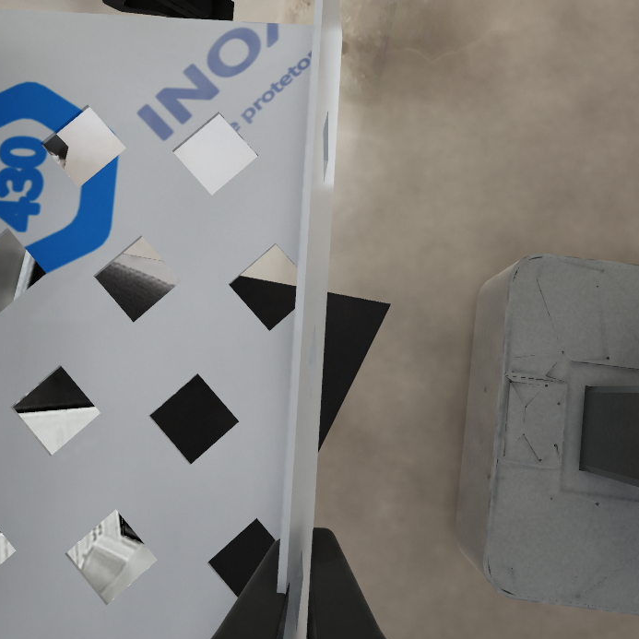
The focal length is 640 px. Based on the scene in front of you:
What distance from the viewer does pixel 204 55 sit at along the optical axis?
0.142 metres

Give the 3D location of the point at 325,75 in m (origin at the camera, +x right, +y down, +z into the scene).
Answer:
(0.001, -0.042, 0.109)

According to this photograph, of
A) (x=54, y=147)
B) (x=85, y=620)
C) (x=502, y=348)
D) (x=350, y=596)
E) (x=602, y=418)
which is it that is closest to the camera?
(x=350, y=596)

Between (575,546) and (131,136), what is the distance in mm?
945

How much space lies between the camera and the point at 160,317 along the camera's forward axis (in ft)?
0.445

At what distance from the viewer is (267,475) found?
132 millimetres

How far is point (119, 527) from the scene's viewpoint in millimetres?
444

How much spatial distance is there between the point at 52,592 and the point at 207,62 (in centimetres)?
11.7

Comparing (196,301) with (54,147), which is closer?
(196,301)

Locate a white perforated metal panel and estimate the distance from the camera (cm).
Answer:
(17,350), 13.5 cm

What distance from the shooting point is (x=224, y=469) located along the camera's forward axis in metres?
0.132

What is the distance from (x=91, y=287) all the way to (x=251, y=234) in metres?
0.036

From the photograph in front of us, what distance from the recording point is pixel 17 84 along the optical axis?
14.1 cm

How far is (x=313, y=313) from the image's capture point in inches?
4.23

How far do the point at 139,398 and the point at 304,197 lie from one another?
0.063 meters

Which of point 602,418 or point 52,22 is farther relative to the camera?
point 602,418

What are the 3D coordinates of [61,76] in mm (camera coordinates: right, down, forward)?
(-57, -54, 142)

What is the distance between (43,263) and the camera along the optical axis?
0.137 meters
